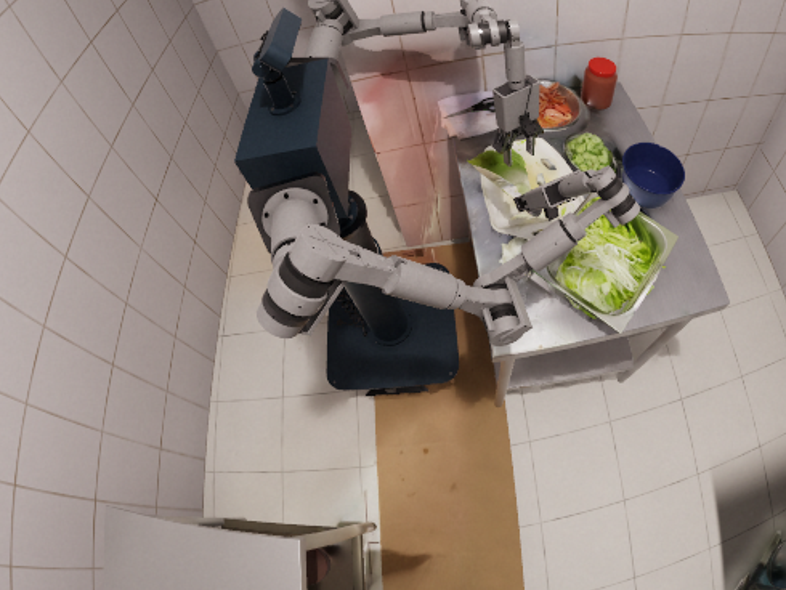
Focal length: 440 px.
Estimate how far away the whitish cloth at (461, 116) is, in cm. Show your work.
True size ≈ 16.5 cm
Opposite edges: (441, 120), (489, 111)
Size in the image = √((489 - 441)² + (120 - 111)²) = 49 px
Depth = focal length · true size / size in the image = 440 · 16.5 / 49 = 148.2 cm
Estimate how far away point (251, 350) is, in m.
2.06
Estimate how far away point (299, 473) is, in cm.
169.6
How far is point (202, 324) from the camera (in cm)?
200.2
